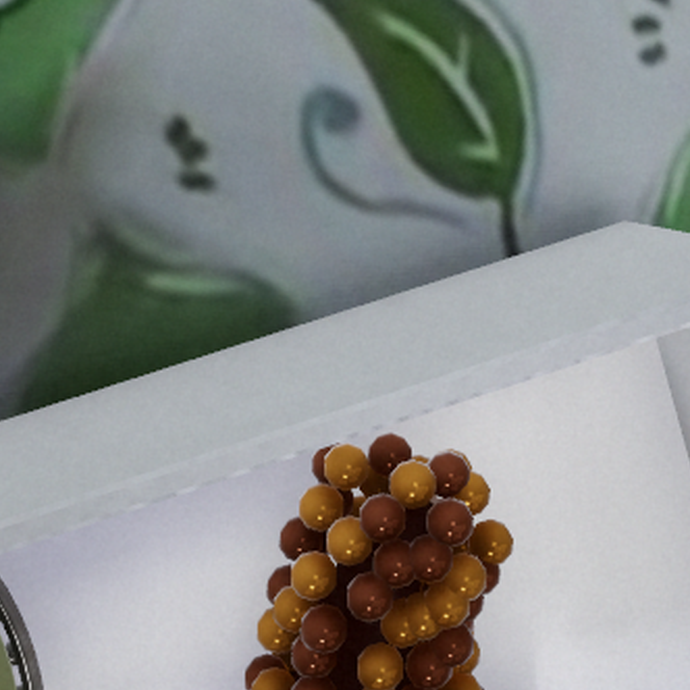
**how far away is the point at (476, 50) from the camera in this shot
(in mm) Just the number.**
109

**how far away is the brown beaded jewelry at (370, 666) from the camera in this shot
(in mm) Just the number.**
98

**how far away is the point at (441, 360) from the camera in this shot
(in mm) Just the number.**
72

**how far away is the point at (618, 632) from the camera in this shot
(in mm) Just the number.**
113

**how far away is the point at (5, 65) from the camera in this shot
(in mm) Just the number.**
108

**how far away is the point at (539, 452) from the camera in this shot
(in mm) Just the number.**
109

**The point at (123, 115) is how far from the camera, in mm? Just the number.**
110

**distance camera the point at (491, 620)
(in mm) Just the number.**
112

